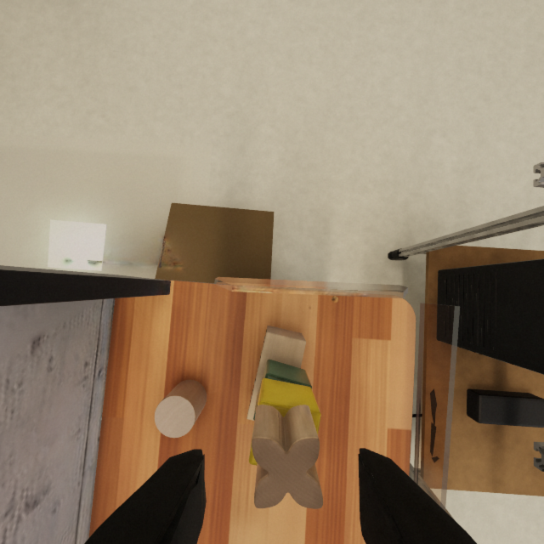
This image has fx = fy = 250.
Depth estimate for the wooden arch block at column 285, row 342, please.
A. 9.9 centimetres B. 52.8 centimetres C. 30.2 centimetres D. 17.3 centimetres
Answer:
D. 17.3 centimetres
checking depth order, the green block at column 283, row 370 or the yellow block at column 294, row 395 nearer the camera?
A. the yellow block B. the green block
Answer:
A. the yellow block
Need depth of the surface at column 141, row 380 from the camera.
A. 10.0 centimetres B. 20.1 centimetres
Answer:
B. 20.1 centimetres
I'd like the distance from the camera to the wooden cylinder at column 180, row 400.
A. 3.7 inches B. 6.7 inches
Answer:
B. 6.7 inches
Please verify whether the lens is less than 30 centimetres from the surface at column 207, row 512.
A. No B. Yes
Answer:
B. Yes
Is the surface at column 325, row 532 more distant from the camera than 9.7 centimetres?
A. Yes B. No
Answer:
A. Yes
